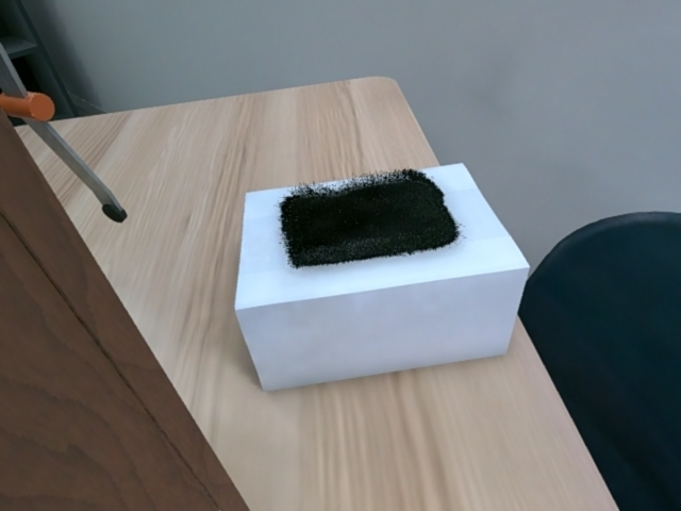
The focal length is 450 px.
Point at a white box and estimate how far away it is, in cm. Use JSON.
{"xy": [439, 287], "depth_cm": 23.5}
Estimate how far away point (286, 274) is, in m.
0.244
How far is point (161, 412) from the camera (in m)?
0.102
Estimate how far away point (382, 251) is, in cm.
24.4
